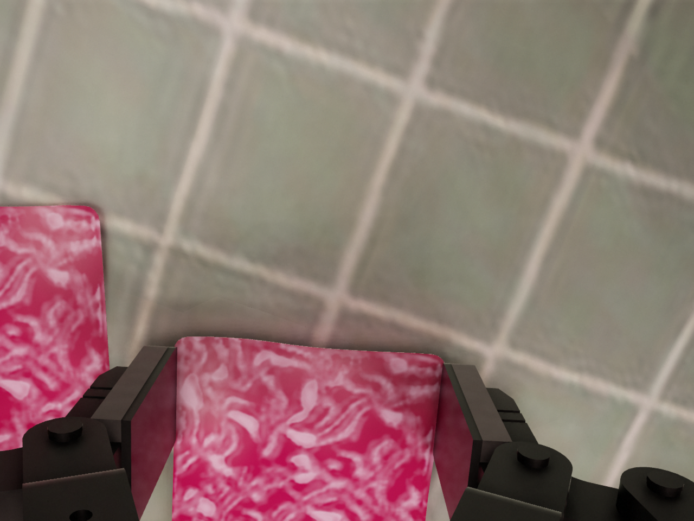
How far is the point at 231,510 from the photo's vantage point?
161mm

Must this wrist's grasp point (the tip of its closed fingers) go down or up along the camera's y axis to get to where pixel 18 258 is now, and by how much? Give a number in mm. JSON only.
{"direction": "up", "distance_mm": 31}

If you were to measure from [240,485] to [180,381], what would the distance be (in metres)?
0.028

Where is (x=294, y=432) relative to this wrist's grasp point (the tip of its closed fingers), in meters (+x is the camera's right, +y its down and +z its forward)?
(-0.003, 0.007, 0.002)

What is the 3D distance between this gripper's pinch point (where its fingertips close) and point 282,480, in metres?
0.020

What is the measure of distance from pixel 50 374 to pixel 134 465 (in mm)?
52

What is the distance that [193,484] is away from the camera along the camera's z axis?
158 mm

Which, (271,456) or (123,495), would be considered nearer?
(123,495)

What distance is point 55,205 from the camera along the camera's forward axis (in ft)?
0.497

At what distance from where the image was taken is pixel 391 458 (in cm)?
15.7

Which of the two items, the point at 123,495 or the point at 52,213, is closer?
the point at 123,495

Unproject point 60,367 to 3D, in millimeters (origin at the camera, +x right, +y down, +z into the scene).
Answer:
(-64, 24, 161)

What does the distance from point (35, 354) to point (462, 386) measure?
0.311ft

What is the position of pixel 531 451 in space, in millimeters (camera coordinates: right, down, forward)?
(28, 30, 111)

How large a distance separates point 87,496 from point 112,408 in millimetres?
36

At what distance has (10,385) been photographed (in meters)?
0.162

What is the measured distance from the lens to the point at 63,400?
163mm

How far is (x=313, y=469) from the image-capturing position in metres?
0.158

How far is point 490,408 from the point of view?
0.428 ft

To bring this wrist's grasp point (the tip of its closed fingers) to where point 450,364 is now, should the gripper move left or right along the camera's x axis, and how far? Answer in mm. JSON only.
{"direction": "right", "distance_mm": 30}

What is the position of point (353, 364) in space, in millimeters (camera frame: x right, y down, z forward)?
(1, 22, 152)

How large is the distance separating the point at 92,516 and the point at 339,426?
0.079m

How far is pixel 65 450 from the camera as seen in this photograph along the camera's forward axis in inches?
4.11

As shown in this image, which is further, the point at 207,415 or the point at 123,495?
the point at 207,415
